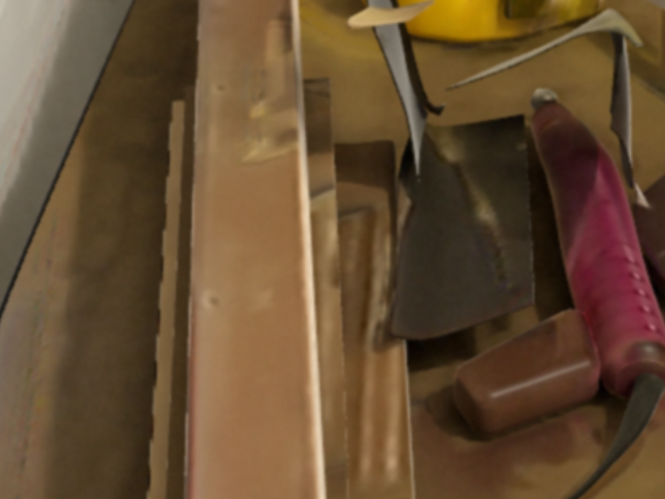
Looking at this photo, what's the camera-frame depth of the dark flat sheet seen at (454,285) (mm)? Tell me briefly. Approximately 693 mm.
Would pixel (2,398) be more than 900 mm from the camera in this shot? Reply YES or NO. NO
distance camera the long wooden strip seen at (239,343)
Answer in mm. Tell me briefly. Roughly 592 mm.
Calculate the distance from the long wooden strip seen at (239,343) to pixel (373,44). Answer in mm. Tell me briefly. My estimate is 310 mm.
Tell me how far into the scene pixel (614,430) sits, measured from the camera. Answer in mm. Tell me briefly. Roughly 666 mm from the viewpoint.
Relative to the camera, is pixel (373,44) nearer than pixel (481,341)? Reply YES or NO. NO
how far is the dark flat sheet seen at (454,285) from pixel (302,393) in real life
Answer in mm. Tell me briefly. roughly 137 mm
